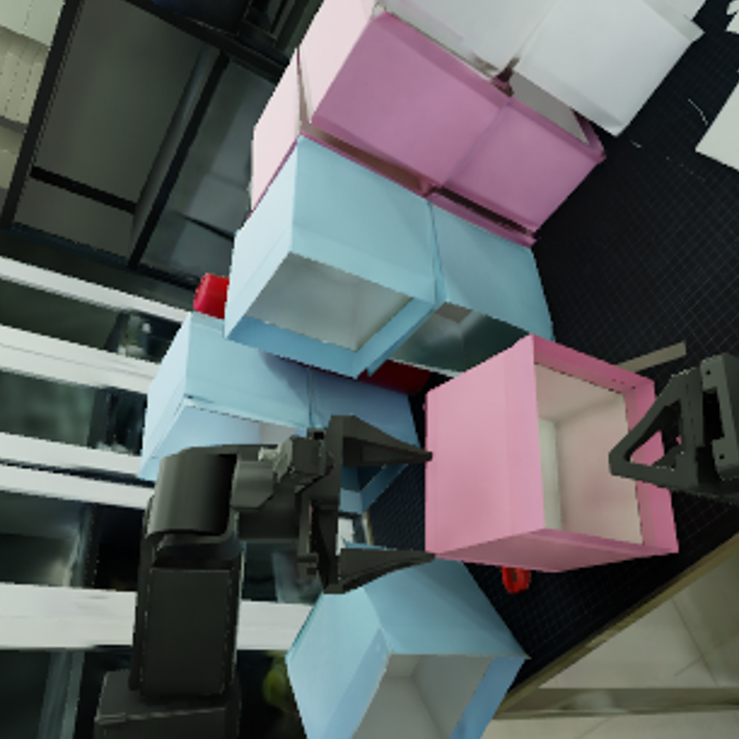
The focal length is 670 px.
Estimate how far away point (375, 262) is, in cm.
63.9
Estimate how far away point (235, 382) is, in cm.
79.7
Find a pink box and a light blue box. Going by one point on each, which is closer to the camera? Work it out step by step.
Pink box: at (409, 124), depth ≈ 66.5 cm
Light blue box: at (414, 689), depth ≈ 77.9 cm
Compare the depths: 66.5 < 77.9
Answer: pink box
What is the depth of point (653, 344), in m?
0.64
